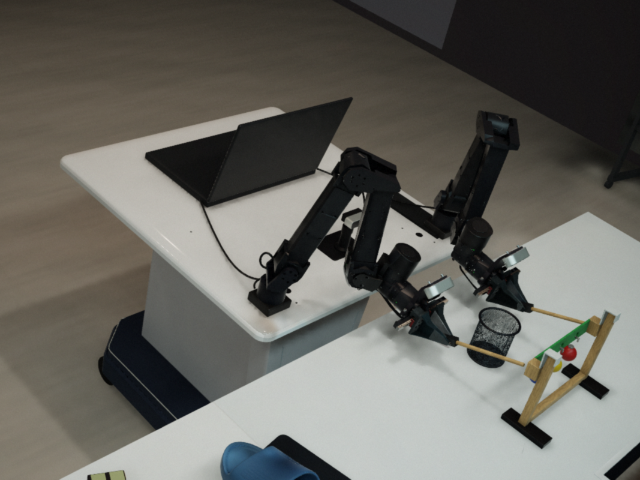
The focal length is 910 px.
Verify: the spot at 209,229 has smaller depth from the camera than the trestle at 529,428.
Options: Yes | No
No

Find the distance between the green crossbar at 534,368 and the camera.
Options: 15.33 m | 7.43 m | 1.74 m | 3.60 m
1.74 m

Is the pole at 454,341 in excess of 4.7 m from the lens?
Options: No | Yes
No

